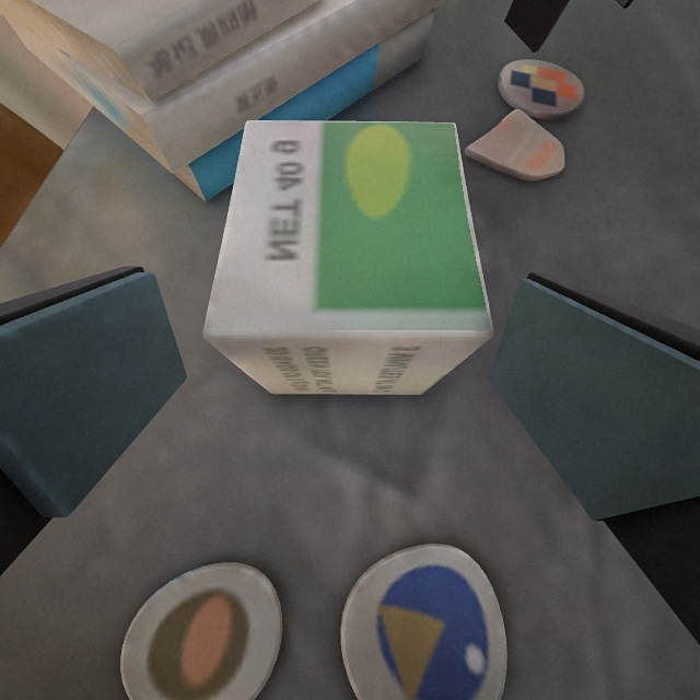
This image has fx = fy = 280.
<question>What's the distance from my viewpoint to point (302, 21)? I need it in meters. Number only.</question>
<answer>0.156</answer>
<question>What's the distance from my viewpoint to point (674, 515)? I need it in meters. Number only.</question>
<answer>0.036</answer>
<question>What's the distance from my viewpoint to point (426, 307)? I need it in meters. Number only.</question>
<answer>0.076</answer>
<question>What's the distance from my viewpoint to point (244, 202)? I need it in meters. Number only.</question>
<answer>0.088</answer>
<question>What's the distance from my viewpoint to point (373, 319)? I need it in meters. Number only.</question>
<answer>0.075</answer>
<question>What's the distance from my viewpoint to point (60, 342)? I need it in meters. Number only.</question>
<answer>0.042</answer>
